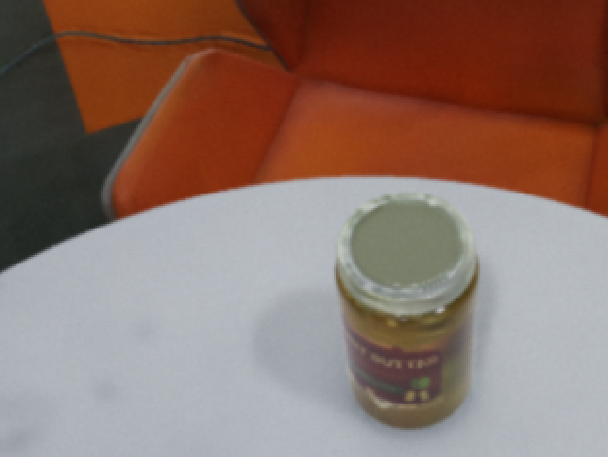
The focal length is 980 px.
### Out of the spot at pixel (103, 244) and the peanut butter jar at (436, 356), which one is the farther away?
the spot at pixel (103, 244)

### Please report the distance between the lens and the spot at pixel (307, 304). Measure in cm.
about 75.1 centimeters

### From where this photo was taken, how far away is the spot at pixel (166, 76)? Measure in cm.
about 207.9 centimeters

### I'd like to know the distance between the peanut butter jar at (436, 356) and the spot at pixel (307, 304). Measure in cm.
about 17.1 centimeters

